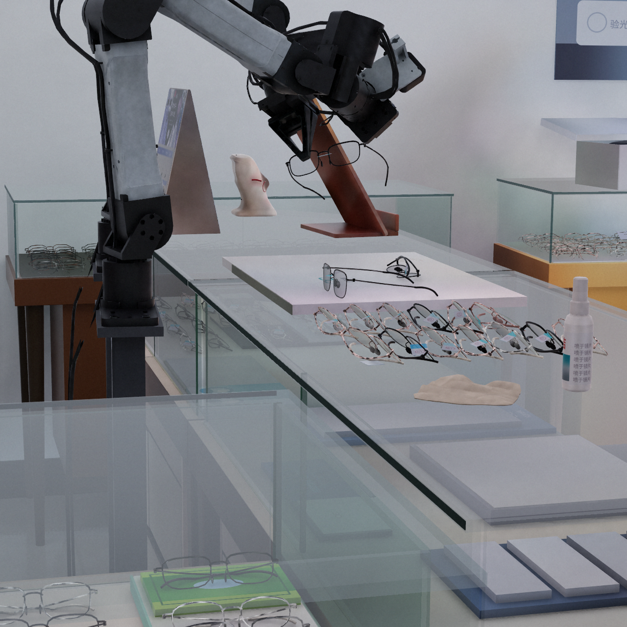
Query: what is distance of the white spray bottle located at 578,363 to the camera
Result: about 1.46 m
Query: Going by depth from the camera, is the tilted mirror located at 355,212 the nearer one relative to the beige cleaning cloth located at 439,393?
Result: no
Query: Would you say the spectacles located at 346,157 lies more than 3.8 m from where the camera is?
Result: no
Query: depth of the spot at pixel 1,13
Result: about 3.94 m
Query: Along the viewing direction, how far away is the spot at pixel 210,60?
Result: about 4.10 m
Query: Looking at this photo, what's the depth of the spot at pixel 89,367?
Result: about 3.70 m
